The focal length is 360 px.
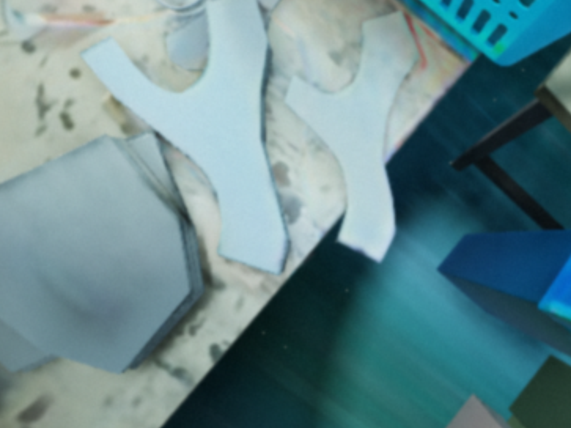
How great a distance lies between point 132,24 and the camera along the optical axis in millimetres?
387

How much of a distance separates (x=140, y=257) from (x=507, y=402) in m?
1.372

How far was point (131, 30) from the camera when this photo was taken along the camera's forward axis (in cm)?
38.7

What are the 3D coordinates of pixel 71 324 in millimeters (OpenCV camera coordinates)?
(-143, 90, 329)

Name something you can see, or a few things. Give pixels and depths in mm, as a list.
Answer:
- forked flat plate (359, 143): 340 mm

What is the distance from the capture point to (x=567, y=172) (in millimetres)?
1094

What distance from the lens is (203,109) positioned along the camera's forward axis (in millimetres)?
345

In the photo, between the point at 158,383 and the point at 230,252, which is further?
the point at 158,383

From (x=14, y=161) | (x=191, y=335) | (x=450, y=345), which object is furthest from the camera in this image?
(x=450, y=345)

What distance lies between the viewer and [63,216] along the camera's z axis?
0.336 metres

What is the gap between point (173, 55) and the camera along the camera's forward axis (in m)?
0.377

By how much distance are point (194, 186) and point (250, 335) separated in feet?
3.305

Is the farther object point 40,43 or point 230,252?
point 40,43

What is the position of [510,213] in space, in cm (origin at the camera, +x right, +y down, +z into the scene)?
(83.8, -0.2, 112.5)

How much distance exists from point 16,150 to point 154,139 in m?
0.122

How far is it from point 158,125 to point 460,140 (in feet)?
3.688

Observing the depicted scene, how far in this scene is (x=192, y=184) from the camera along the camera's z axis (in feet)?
1.209

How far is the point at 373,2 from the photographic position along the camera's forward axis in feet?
1.153
